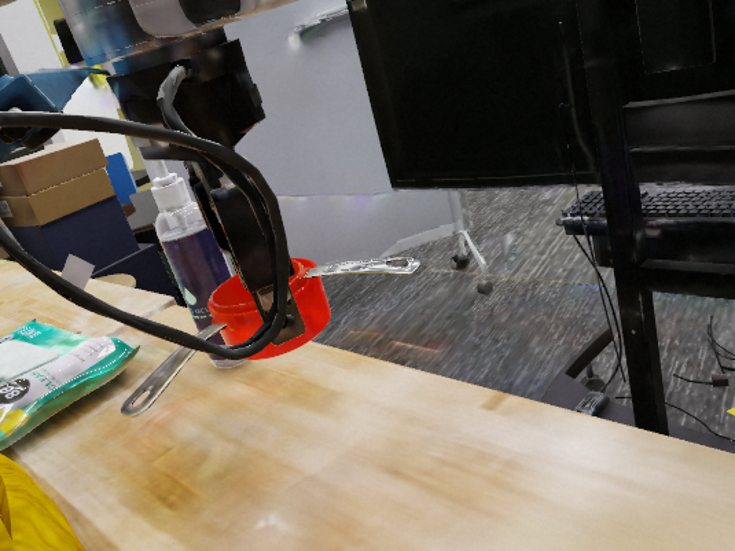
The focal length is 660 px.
> camera distance: the spot at pixel (43, 393) less than the red measuring cup at (355, 265)? Write 1 for yes and 0 for no.
0
> camera distance: the spot at pixel (286, 324) less than the spot at pixel (216, 340)? Write 1 for yes and 0 for no.
1
> camera distance: the spot at pixel (264, 6) less than the spot at pixel (46, 344)? Write 1 for yes and 0 for no.
1
